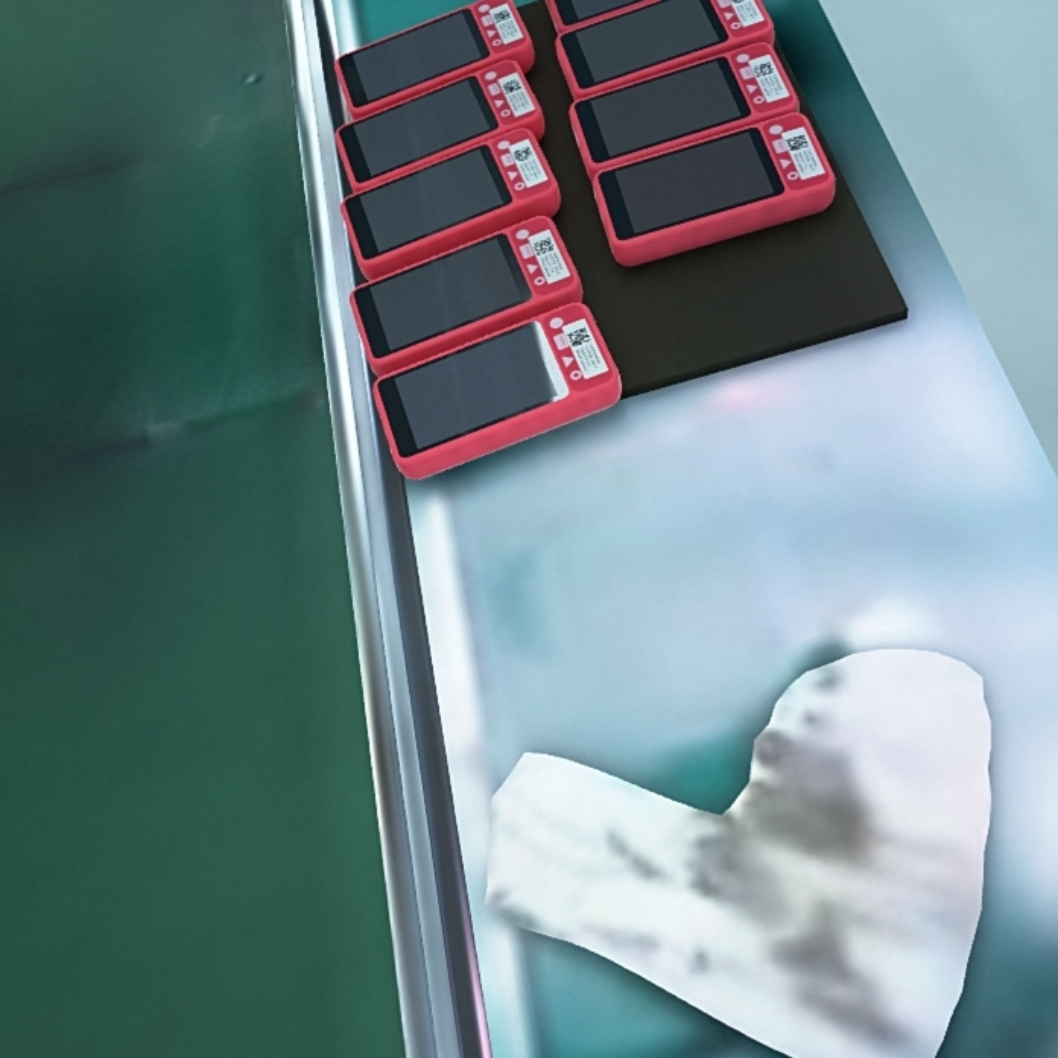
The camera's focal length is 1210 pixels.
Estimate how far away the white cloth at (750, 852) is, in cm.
48.3
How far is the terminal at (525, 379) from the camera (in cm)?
61.3
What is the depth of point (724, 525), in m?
0.581
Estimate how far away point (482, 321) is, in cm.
64.2
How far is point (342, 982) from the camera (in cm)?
51.7
